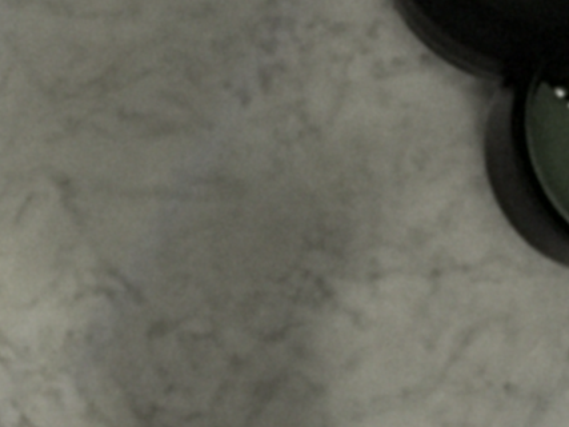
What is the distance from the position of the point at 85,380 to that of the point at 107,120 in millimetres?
125

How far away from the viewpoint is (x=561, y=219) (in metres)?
0.232

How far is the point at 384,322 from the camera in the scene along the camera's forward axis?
26.9 centimetres

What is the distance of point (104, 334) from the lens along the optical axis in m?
0.273

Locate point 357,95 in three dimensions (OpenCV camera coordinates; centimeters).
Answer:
(3.4, -5.5, 28.3)

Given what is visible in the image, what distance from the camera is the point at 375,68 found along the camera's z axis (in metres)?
0.285

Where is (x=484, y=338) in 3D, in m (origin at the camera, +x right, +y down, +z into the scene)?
(0.092, 0.055, 0.266)

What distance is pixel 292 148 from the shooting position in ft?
0.922

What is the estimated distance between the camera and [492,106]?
0.266 m

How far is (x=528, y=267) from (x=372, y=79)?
11.3cm

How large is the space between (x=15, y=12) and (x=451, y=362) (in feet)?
0.928

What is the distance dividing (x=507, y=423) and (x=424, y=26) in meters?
0.183

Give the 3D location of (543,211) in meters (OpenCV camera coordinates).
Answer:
(0.104, -0.003, 0.233)

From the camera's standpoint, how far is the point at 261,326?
27.1 centimetres

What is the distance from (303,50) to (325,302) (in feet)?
0.390

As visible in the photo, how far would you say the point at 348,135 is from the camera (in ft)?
0.921

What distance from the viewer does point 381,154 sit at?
279 mm
